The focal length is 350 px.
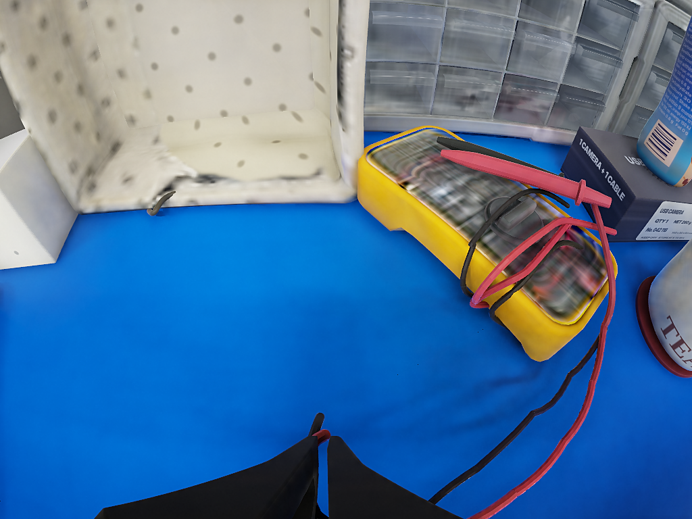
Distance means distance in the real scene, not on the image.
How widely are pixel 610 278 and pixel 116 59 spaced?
37.1 cm

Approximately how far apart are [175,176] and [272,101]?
9.7 cm

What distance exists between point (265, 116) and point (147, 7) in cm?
13.5

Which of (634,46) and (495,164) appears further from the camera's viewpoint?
(634,46)

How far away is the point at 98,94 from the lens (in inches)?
8.94

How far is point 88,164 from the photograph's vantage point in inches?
9.19

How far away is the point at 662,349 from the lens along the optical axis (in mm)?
163

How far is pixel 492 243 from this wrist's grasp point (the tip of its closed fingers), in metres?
0.130

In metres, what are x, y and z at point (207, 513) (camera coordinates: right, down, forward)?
(-0.018, 0.033, 0.034)

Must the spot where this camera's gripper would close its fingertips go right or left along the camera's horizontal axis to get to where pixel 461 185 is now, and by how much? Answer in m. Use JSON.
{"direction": "right", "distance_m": 0.076}

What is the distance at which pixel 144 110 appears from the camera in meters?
0.252

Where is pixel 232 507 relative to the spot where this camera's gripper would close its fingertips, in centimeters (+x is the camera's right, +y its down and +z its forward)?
(-0.9, -2.6, -5.9)

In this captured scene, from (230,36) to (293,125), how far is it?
0.090 m

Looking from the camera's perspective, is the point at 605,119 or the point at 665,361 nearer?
the point at 665,361

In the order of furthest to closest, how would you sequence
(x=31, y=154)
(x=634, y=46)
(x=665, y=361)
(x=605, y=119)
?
(x=605, y=119), (x=634, y=46), (x=31, y=154), (x=665, y=361)

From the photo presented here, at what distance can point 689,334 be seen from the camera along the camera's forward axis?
0.451 feet

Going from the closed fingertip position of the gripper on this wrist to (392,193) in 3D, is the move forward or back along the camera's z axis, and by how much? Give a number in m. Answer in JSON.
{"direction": "forward", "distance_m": 0.104}

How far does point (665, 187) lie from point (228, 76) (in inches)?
14.30

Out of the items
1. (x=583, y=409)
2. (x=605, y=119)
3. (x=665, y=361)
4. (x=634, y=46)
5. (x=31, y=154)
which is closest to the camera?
(x=583, y=409)

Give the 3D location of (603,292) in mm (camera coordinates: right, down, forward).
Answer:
(136, 17, 151)

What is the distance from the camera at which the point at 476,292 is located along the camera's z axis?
0.512 feet

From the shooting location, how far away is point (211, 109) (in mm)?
259

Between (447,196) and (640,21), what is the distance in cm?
27.2

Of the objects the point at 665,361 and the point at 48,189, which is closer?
the point at 665,361

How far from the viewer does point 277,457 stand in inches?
2.63

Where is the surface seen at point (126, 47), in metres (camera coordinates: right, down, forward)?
(-0.174, -0.168, 0.204)

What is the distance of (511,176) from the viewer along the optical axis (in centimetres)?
17.6
